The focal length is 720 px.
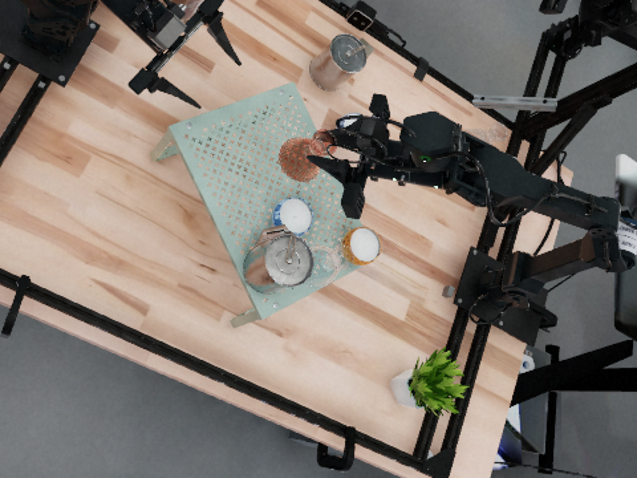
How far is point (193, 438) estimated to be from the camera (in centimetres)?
195.4

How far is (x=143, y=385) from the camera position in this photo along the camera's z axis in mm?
1924

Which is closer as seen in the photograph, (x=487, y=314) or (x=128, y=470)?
(x=487, y=314)

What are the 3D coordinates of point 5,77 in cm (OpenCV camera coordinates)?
(-48.1, -24.8, 110.7)

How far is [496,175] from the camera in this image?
953 mm

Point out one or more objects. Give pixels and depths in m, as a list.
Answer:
- green potted plant (435, 393): 1.243 m
- reddish glass dish (292, 152): 1.067 m
- lidded metal candle tin (259, 284): 1.044 m

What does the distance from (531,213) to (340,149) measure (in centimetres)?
46.7

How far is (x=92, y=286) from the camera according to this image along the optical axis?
3.689 feet

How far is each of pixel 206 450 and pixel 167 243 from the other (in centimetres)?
96.6

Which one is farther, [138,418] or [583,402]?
[583,402]

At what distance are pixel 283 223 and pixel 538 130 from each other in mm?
685

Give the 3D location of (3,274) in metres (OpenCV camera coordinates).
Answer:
(-0.462, 0.052, 1.055)

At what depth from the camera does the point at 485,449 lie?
1.378 metres

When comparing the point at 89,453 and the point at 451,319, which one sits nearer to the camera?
the point at 451,319

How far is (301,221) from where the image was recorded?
1.099m

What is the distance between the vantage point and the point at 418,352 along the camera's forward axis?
1355 mm

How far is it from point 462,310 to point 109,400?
39.49 inches

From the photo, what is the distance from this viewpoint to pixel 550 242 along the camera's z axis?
1546 millimetres
